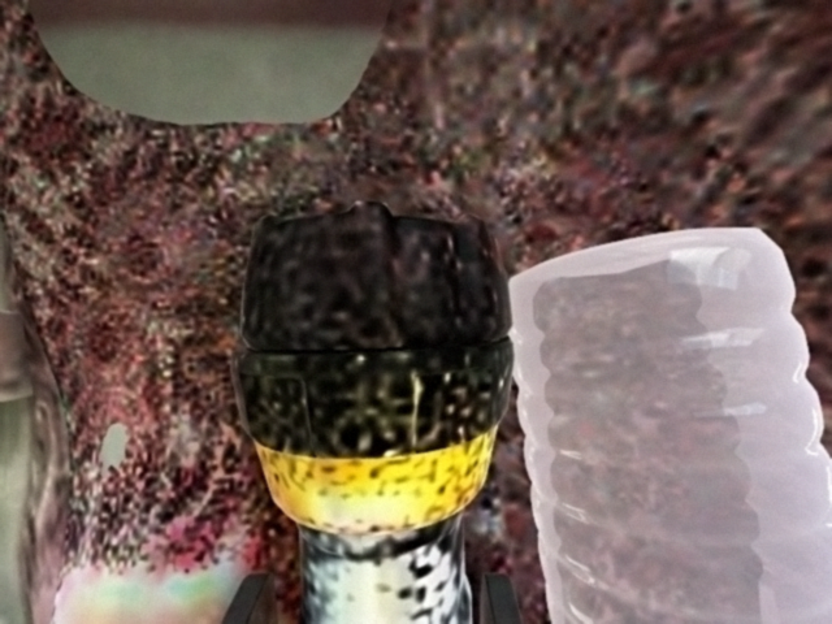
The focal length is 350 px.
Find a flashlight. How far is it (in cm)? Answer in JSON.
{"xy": [369, 364], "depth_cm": 5.7}
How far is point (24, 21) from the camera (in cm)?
9.6
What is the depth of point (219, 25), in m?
0.101
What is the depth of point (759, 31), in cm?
9.0
